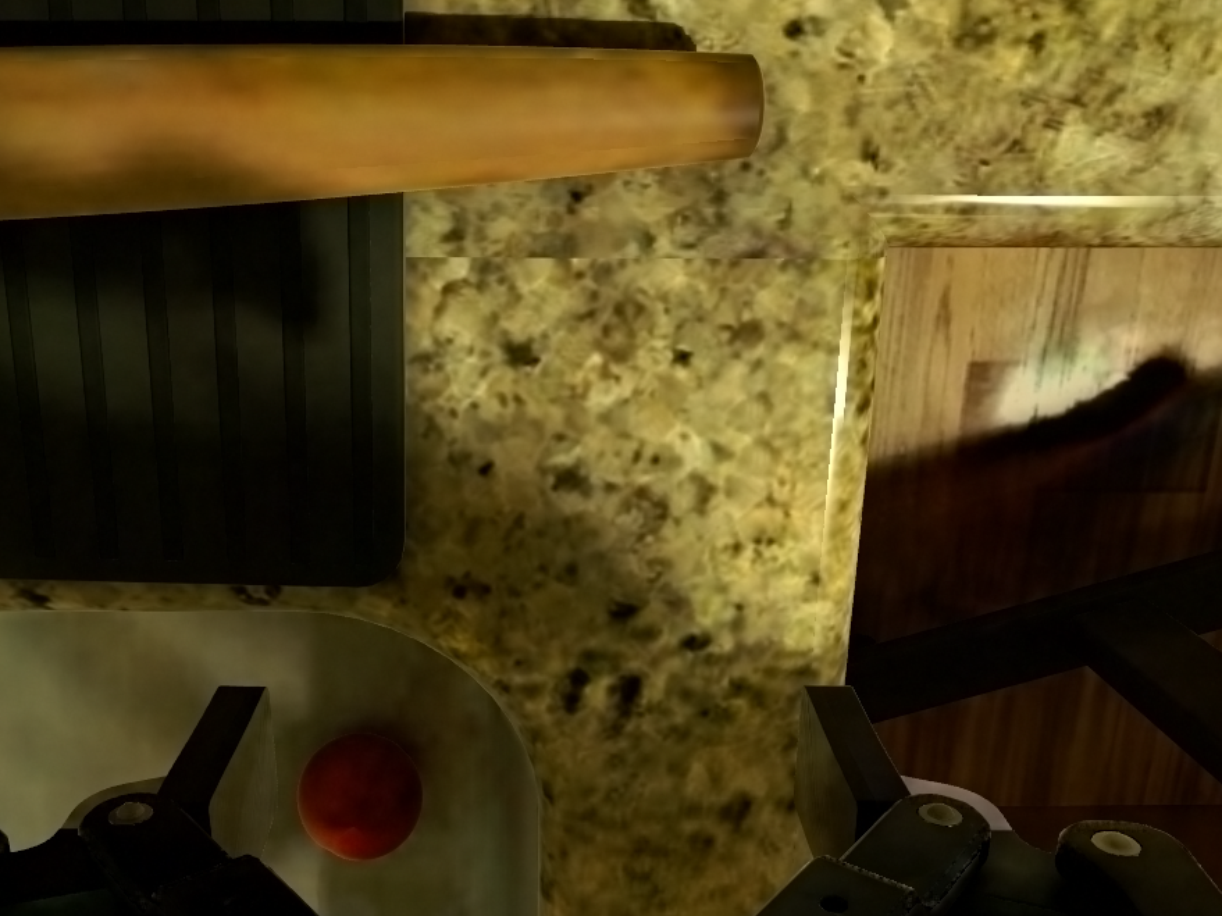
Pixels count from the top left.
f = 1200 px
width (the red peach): 6.4 cm
